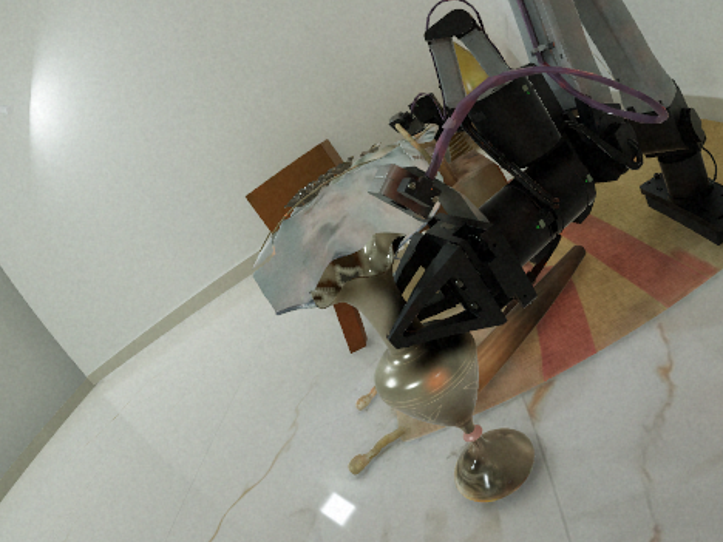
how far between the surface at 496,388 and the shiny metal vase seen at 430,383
Estimated: 9.0 inches.
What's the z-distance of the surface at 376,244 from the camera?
Estimated at 13.1 inches.
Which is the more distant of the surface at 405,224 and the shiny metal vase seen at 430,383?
It's the surface at 405,224.
